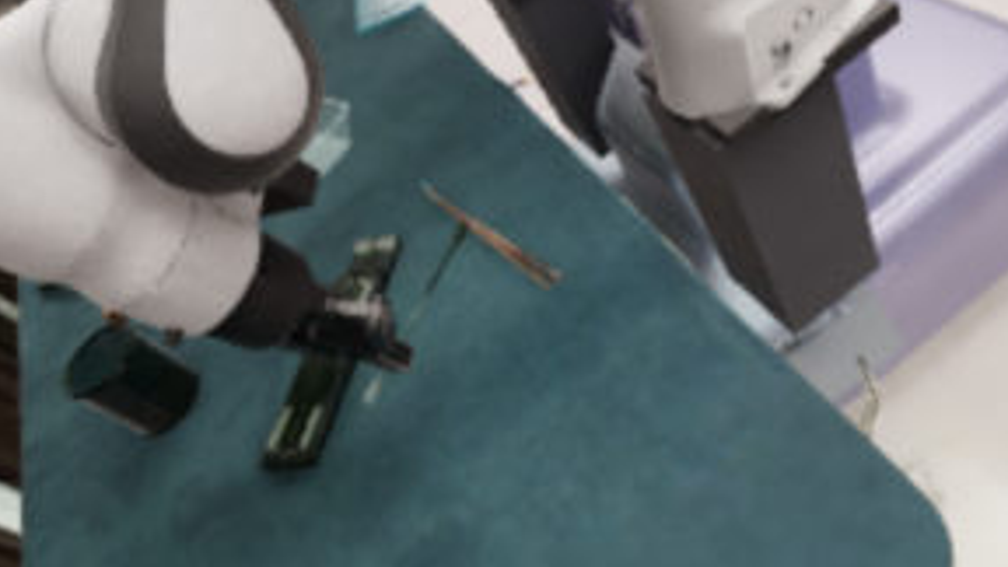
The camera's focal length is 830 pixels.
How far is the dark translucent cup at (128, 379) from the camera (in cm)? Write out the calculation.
Real size ≈ 13.0 cm
Opposite edges: (78, 346), (185, 417)
Size in pixels = √((185 - 78)² + (417 - 346)²) = 128 px
Distance = focal length · real size / size in pixels = 830 · 13.0 / 128 = 84.3 cm
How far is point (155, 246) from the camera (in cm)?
44.7
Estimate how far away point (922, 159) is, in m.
1.113
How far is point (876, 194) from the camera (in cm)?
111.6
